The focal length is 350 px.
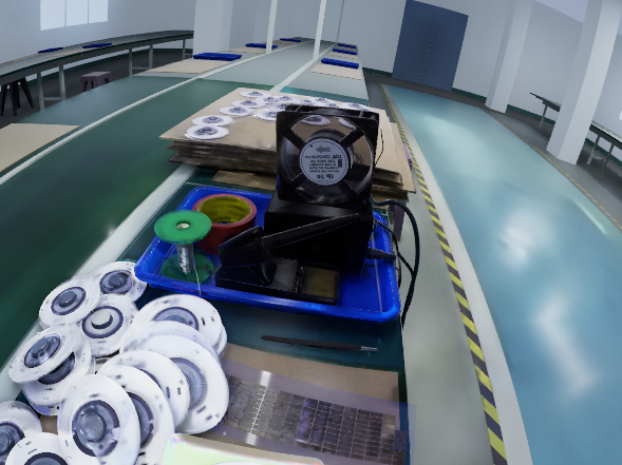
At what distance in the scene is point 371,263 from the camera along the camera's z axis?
50.3 cm

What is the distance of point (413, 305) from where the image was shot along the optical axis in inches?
57.76

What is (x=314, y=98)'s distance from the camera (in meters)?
1.055

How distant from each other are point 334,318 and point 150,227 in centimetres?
31.5

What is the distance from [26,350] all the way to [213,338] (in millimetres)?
210

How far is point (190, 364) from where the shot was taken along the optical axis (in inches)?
11.22

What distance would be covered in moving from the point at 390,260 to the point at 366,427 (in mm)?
239

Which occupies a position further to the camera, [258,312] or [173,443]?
[258,312]

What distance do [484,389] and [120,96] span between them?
1791 mm

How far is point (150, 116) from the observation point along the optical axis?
0.977 metres

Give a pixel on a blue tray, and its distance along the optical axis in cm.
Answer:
(373, 283), 46.7 cm

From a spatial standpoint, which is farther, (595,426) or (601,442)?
(595,426)

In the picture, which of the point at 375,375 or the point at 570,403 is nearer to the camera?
the point at 375,375

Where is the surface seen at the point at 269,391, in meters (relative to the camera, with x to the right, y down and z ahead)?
(-0.039, 0.152, 0.310)

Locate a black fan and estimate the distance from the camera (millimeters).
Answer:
[333,163], 408 millimeters

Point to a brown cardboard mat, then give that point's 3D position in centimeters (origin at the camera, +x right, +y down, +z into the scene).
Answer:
(297,370), at (-1.4, 14.0, 33.7)

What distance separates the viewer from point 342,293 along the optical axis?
44.2cm

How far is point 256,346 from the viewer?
35.9 cm

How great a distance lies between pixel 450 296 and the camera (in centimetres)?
154.0

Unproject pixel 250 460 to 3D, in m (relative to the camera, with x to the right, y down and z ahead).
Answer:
(-0.044, 0.169, 0.219)
